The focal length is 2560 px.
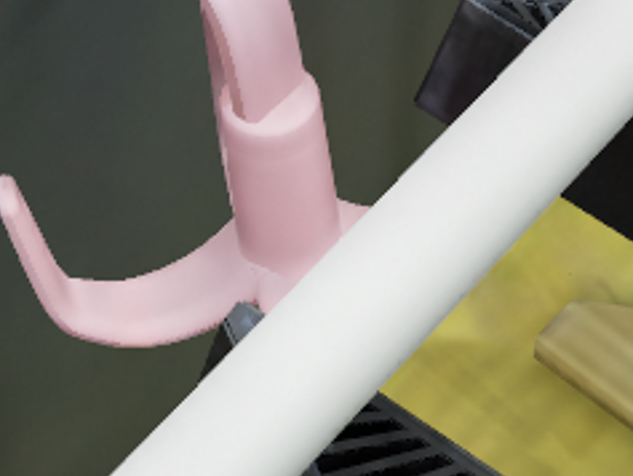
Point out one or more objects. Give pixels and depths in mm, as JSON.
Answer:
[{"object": "pink hook", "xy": [257, 46], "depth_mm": 294}]

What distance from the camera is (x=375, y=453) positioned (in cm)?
28.7

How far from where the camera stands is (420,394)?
77.7cm

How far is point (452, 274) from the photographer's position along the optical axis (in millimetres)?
243

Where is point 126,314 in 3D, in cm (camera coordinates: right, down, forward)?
(-2.4, 1.0, 32.8)

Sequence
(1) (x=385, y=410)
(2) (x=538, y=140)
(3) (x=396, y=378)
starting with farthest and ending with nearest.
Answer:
1. (3) (x=396, y=378)
2. (1) (x=385, y=410)
3. (2) (x=538, y=140)

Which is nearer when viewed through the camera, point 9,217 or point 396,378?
point 9,217

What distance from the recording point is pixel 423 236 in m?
0.242

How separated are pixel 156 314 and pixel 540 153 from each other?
0.299 feet

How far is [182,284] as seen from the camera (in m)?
0.329

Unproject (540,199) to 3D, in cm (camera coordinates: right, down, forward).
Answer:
(2.2, -0.4, 25.0)

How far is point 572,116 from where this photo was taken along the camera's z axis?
0.251 m

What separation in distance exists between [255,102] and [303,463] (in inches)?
2.88

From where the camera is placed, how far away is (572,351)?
0.769 meters

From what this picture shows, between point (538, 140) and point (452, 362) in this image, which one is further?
point (452, 362)

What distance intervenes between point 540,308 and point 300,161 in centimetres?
49.3

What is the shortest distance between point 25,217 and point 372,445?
0.053 meters

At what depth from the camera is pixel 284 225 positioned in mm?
314
